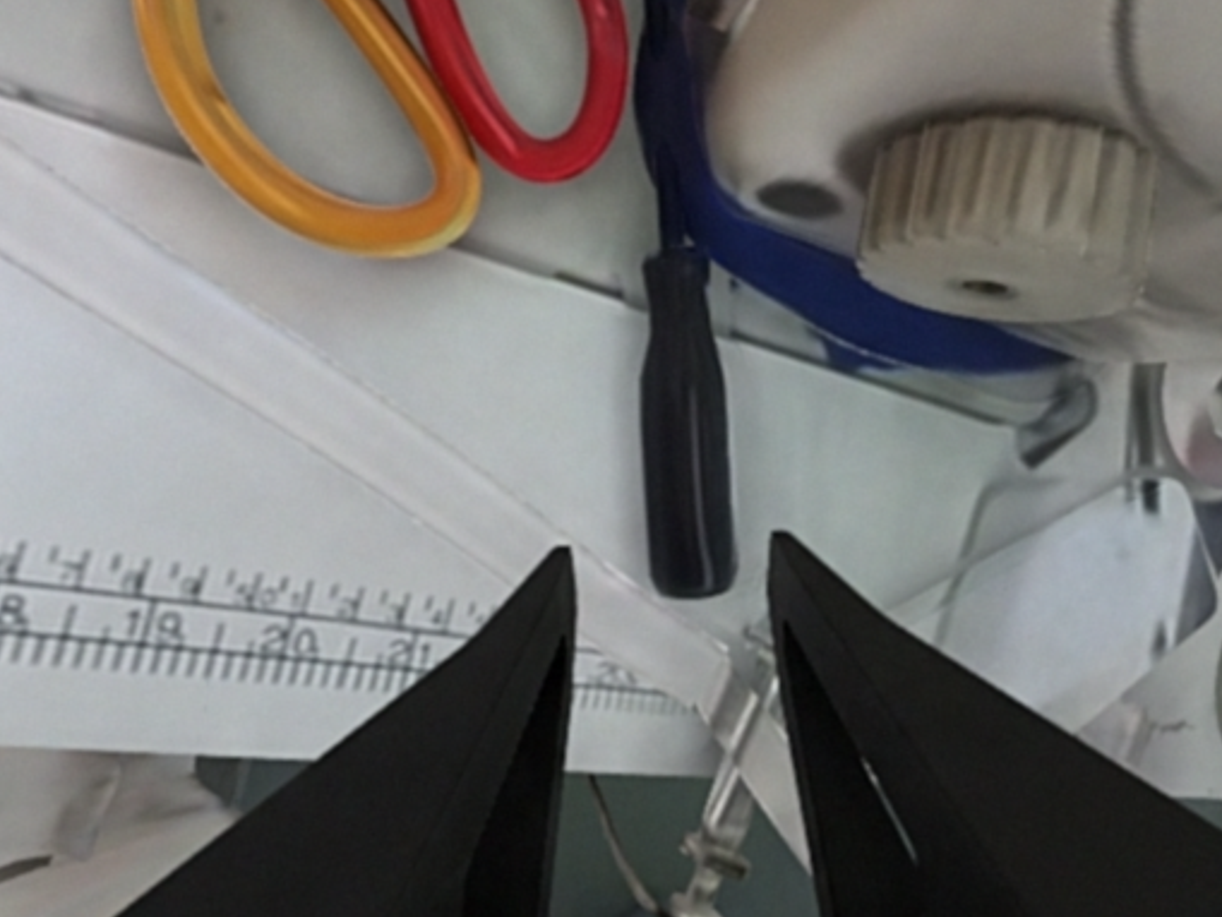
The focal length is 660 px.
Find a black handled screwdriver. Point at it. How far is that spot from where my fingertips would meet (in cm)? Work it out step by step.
Where the fingertips would meet: at (670, 569), depth: about 11.5 cm
Black handled screwdriver: at (697, 435), depth: about 15.8 cm
Ahead = object depth - fingertip depth = 15.8 - 11.5 = 4.3 cm
Right of the fingertips: about 0.8 cm
Down from the fingertips: about -2.2 cm
Straight-line distance = sqrt(ahead^2 + right^2 + down^2) = sqrt(4.3^2 + 0.8^2 + (-2.2)^2) = 4.9 cm
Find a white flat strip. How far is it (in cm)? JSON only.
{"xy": [102, 253], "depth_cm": 12.8}
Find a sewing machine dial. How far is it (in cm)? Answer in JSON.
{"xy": [961, 210], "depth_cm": 9.5}
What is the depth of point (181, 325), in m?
0.133
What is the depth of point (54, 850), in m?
0.224
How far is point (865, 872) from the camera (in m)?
0.083
